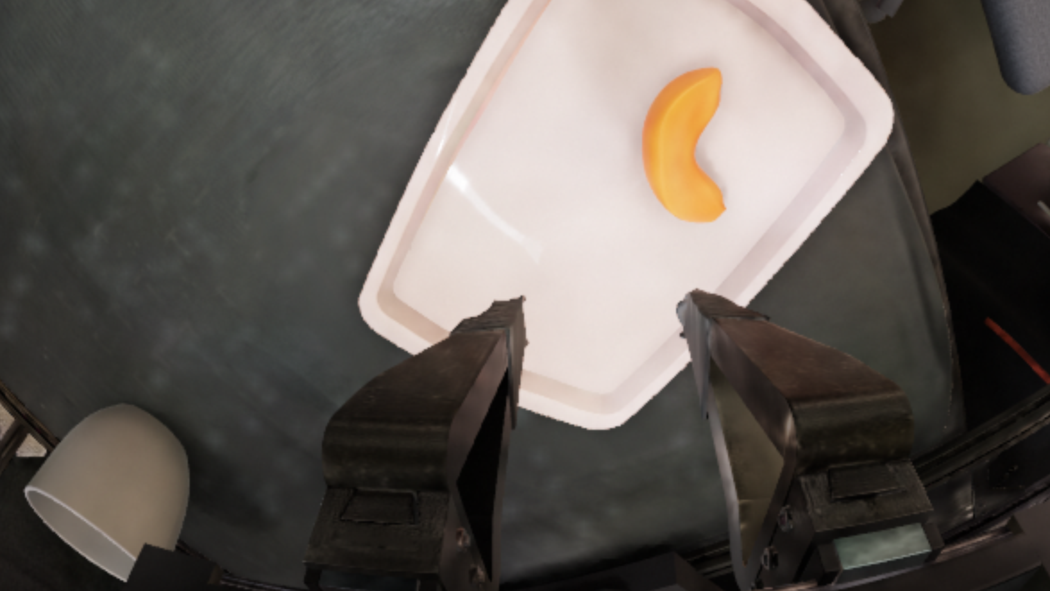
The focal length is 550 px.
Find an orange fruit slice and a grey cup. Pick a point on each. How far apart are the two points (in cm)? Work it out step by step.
Orange fruit slice: at (666, 138), depth ≈ 18.8 cm
Grey cup: at (84, 480), depth ≈ 22.6 cm
Difference across the image ≈ 40.1 cm
Depth difference = 22.6 - 18.8 = 3.8 cm
Straight-line distance = √(difference across the image² + depth difference²) = √(40.1² + 3.8²) = 40.3 cm
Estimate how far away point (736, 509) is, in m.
0.10
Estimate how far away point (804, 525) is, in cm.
6.7
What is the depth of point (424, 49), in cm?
19.0
